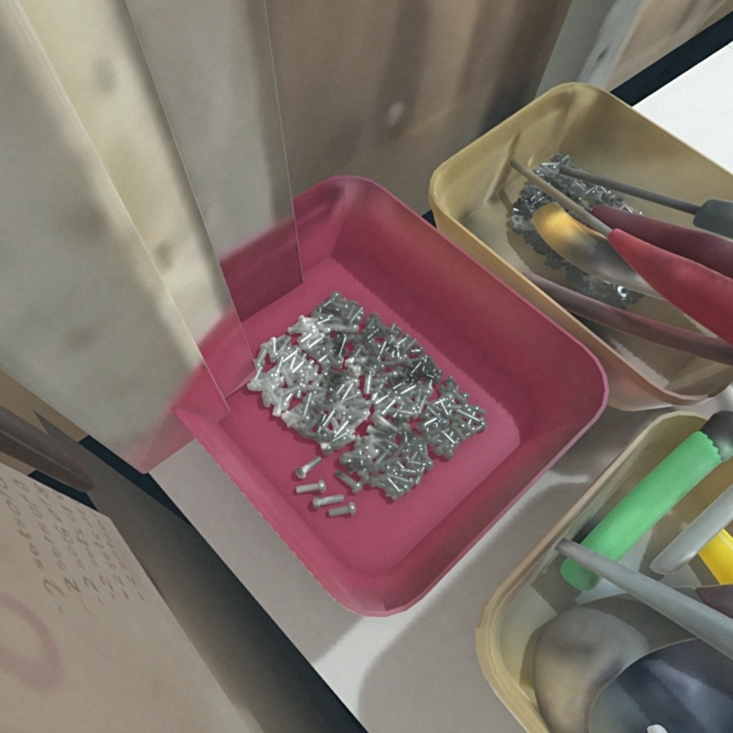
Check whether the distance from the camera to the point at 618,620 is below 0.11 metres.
No
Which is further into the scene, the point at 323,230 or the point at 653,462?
point at 323,230
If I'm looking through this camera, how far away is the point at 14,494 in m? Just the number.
0.180
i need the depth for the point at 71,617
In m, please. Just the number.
0.155
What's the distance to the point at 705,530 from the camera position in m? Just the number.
0.243
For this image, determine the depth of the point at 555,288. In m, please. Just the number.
0.310
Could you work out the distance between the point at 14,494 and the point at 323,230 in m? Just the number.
0.206
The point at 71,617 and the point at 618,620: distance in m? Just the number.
0.210
